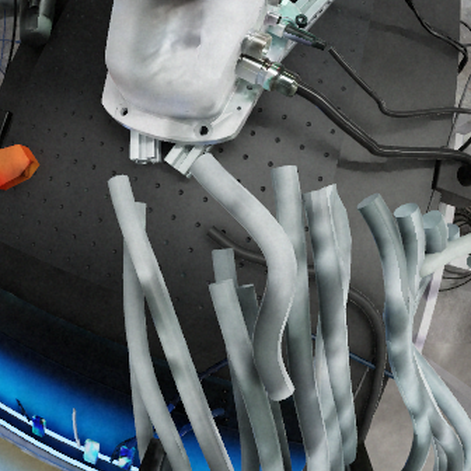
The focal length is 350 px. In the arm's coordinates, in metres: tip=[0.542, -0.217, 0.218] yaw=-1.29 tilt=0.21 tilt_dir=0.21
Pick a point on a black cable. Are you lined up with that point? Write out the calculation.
Black cable: at (405, 152)
Going straight down, the gripper lands at: (257, 316)
Error right in the image ≈ 0.138 m
Error up in the image ≈ 0.156 m
Image right, in the arm's axes = (cos(yaw), sin(yaw)) = (cos(-1.29), sin(-1.29)) = (0.277, -0.961)
Image up, in the arm's axes = (-sin(yaw), cos(yaw)) = (0.961, 0.277)
Move = error right * image right + error up * image up = 0.138 * (0.277, -0.961) + 0.156 * (0.961, 0.277) = (0.188, -0.089) m
New position = tip + move = (0.542, -0.217) + (0.188, -0.089) = (0.730, -0.306) m
Distance to move = sqrt(0.188^2 + (-0.089)^2) = 0.208 m
Lined up (within 0.02 m)? 0.208 >= 0.02, so no
